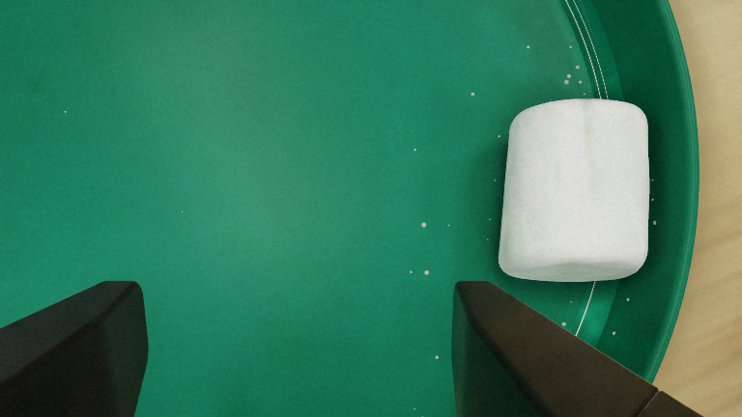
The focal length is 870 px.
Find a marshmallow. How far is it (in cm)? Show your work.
Pixel: (577, 144)
Opposite edges: (504, 188), (649, 191)
Apparent size = sqrt((649 - 504)^2 + (191 - 188)^2) = 145 px
True size: about 2.5 cm
Depth = focal length * true size / apparent size = 870 * 2.5 / 145 = 15.0 cm
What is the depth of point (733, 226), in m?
0.18
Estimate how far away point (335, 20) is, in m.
0.18
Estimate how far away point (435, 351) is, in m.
0.17
